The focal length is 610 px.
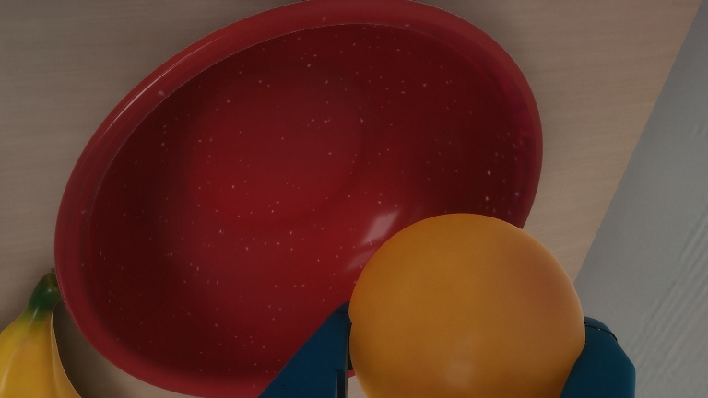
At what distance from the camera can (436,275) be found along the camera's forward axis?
0.135m

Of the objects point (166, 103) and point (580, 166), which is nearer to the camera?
point (166, 103)

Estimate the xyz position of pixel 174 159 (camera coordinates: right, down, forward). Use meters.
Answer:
(-0.065, -0.014, 0.221)

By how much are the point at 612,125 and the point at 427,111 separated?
120 mm

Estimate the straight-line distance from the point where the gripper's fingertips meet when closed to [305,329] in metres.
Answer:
0.104

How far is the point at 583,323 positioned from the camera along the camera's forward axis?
0.143m

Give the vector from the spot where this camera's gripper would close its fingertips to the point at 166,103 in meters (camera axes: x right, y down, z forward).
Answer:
(-0.075, -0.059, 0.032)

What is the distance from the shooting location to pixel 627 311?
1.311 feet

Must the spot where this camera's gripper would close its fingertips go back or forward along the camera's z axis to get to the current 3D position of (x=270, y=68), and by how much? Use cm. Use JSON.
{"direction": "forward", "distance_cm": 4.7}

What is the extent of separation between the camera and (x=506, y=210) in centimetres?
23.3

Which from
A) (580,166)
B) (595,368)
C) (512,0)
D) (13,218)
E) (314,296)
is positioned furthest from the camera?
(580,166)

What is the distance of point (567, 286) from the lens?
0.142 m

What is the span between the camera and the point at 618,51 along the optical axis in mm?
274

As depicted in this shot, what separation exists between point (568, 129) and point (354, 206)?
0.113m

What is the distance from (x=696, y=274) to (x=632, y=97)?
0.394ft

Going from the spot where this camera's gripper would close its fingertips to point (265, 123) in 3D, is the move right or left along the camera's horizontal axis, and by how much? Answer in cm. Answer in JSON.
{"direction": "left", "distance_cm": 4.7}

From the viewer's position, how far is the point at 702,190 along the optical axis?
33.4 cm

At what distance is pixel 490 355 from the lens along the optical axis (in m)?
0.127

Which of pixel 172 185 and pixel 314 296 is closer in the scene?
pixel 172 185

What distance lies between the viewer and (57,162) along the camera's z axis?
0.684ft

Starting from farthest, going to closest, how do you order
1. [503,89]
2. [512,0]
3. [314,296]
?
[314,296]
[512,0]
[503,89]

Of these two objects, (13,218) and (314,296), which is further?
(314,296)

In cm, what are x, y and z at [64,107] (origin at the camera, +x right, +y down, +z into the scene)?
(-9.4, -3.0, 19.8)

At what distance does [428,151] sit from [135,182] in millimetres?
115

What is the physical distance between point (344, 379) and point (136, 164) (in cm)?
11.6

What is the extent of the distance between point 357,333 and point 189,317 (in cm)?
11.3

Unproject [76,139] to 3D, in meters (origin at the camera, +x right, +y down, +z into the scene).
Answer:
(-0.094, -0.020, 0.206)
